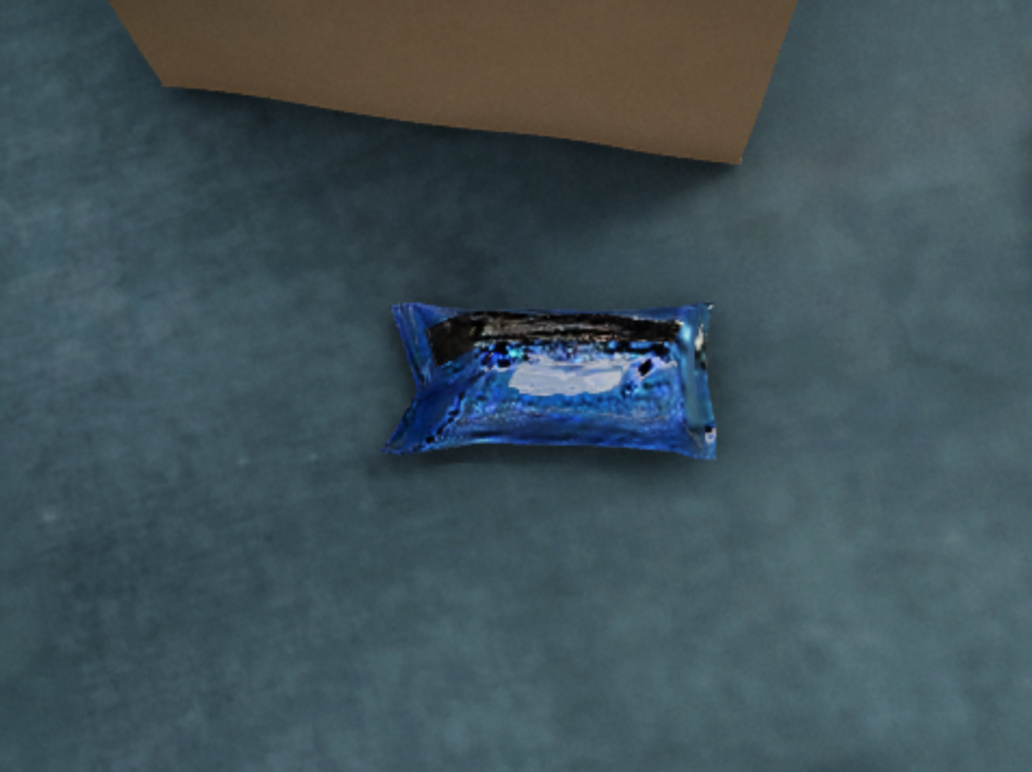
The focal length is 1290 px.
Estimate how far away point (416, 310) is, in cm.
48.2
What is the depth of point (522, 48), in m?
0.433
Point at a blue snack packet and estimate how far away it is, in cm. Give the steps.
Position in the image: (520, 392)
Edge pixels: (415, 380), (707, 380)
Size in pixels = 707 − 415 = 292 px
True size ≈ 10.8 cm
Distance from the camera = focal length × true size / size in pixels = 1290 × 10.8 / 292 = 47.7 cm
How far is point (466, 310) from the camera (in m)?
0.476
